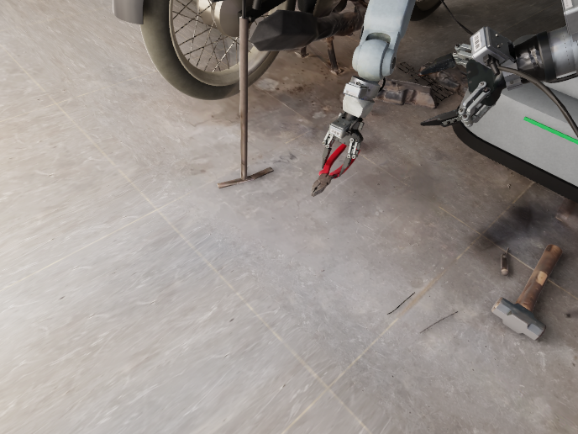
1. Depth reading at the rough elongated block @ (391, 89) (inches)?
I'd estimate 59.6 in.
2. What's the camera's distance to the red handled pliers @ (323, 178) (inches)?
The camera is 43.1 in from the red handled pliers @ (323, 178).
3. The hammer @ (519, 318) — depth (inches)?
35.9 in or so.
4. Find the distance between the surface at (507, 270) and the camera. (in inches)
The surface at (507, 270) sits about 40.7 in away.
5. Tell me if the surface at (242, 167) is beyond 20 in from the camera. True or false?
true
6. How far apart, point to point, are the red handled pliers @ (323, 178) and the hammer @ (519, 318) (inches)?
21.9 in or so.
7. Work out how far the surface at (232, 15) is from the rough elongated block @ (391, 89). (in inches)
My estimate is 26.1 in.
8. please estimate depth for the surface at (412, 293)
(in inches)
Close to 38.6 in.
